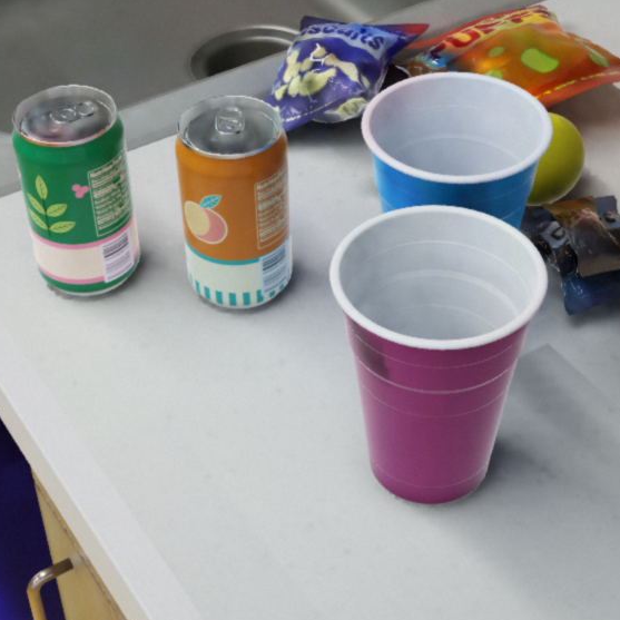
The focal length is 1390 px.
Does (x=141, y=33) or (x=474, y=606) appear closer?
(x=474, y=606)

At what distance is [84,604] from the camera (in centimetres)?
94.0

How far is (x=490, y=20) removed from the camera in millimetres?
917

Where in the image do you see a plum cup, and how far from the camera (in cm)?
(478, 301), 64.1 cm

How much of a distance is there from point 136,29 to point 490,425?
708 mm

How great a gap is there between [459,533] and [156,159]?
337mm

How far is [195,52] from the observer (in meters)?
1.197

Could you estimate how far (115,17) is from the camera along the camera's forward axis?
123.2 cm

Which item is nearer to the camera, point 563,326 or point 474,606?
point 474,606

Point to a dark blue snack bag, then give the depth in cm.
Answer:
(580, 257), 71.2 cm

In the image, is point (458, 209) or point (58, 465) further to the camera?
point (58, 465)

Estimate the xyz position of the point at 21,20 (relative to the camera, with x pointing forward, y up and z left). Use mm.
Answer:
(1214, 254, 253)

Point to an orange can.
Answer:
[244,169]

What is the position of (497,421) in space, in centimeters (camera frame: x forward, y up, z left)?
(62.7, -5.0, -8.4)

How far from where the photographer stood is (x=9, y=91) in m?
1.148

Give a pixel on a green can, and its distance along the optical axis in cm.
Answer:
[75,238], 73.0 cm

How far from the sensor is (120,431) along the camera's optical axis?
0.690m

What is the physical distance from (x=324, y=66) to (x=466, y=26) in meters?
0.140

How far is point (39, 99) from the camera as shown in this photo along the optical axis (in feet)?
2.387

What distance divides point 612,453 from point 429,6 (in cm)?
43.8

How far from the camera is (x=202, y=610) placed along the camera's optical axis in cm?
61.0
